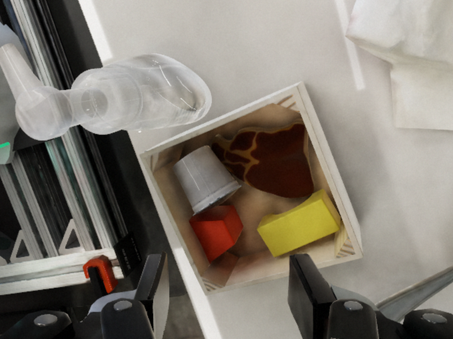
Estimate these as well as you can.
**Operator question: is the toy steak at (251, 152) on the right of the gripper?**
yes

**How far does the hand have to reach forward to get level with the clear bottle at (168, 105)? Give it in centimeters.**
approximately 12.9 centimeters

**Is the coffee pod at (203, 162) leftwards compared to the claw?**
yes

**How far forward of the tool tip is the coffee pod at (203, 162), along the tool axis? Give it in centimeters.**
approximately 17.6 centimeters

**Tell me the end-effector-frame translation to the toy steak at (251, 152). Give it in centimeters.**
right by 2.9 centimeters, then up by 1.9 centimeters, then forward by 18.9 centimeters

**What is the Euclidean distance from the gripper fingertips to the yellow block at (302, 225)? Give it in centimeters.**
approximately 17.9 centimeters

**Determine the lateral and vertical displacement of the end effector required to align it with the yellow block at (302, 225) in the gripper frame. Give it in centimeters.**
right by 6.9 centimeters, then down by 3.6 centimeters

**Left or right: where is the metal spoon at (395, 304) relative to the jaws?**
right

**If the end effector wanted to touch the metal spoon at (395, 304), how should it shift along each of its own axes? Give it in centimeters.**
right by 11.7 centimeters, then down by 6.8 centimeters, then forward by 9.5 centimeters

